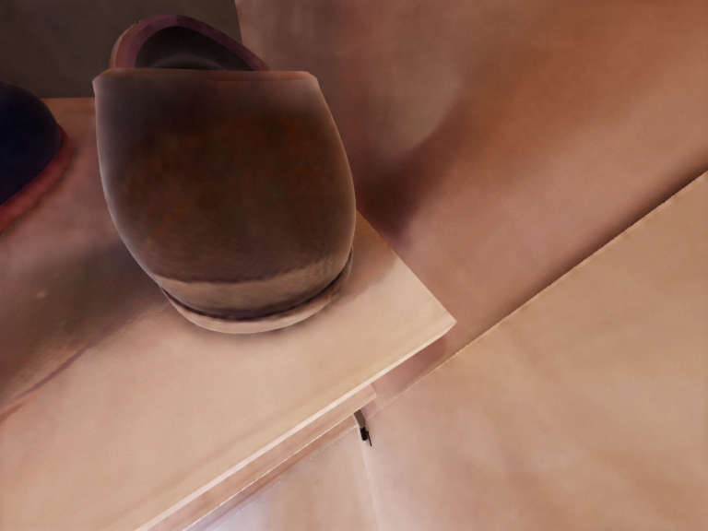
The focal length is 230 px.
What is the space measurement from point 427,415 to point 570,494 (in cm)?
8.5

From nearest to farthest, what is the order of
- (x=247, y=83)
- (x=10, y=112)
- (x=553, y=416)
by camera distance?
(x=247, y=83) → (x=553, y=416) → (x=10, y=112)

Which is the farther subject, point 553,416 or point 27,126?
point 27,126

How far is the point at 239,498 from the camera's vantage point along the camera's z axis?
33.6 cm

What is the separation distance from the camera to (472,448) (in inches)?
4.14

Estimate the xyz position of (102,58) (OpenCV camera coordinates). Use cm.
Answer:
(-22.5, -18.5, 20.3)

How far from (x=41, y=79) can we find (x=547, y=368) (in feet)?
1.304

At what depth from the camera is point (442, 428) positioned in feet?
0.419

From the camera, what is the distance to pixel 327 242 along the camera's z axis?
0.072m

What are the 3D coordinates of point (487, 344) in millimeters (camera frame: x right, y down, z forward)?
(52, 31, 89)

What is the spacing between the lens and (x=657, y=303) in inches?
1.77

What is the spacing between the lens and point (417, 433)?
0.162 meters

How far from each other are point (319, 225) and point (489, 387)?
3.59 inches

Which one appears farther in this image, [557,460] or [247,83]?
[557,460]

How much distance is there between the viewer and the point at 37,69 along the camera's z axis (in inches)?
7.48

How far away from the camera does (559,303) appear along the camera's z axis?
6.2 cm

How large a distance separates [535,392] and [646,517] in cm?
2.8
